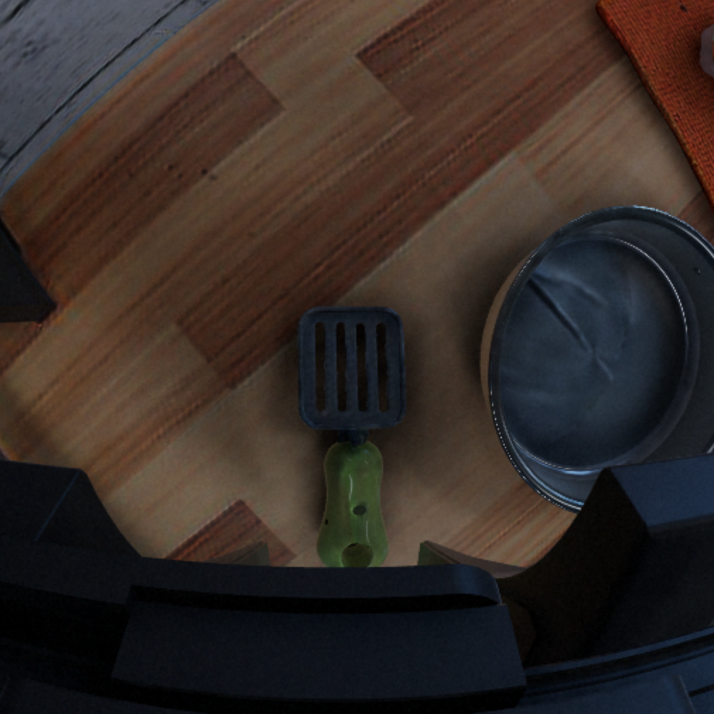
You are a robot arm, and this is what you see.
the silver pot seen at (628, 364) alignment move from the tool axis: Right by 104 mm, up by 36 mm
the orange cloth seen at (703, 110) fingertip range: 206 mm
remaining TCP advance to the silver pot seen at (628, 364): 48 mm
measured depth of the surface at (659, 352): 179 mm
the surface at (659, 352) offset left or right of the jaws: Right by 119 mm
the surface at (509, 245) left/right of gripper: Right
